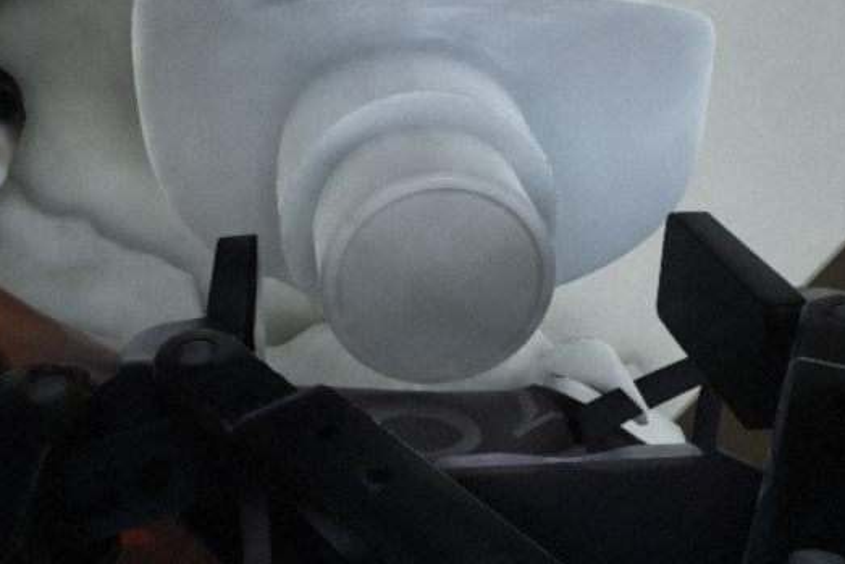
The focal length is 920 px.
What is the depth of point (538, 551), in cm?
7.9
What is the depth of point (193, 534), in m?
0.122
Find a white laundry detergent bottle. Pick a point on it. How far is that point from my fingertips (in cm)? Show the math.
Where the fingertips would meet: at (454, 253), depth ≈ 17.5 cm
White laundry detergent bottle: at (391, 21), depth ≈ 20.0 cm
Ahead = object depth − fingertip depth = 20.0 − 17.5 = 2.5 cm
Right of the fingertips ≈ -1.0 cm
Down from the fingertips ≈ -5.0 cm
Total distance = √(ahead² + right² + down²) = √(2.5² + (-1.0)² + (-5.0)²) = 5.7 cm
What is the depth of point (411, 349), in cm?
16.8
